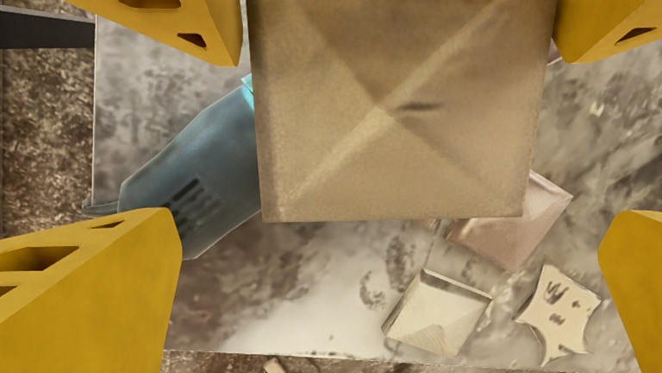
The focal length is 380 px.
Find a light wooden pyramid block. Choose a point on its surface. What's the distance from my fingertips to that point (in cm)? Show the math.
Where the fingertips would meet: pixel (390, 235), depth ~ 8.4 cm
Light wooden pyramid block: pixel (448, 317), depth ~ 30.4 cm
Forward = object depth - fingertip depth = 30.4 - 8.4 = 22.0 cm
Right of the fingertips ~ 8.1 cm
Down from the fingertips ~ 9.4 cm
Distance = sqrt(forward**2 + right**2 + down**2) = sqrt(22.0**2 + 8.1**2 + 9.4**2) = 25.3 cm
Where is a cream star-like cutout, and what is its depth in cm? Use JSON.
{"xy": [561, 333], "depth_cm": 34.2}
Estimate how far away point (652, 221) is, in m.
0.071
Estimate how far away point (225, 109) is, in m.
0.186
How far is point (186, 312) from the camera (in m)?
0.277
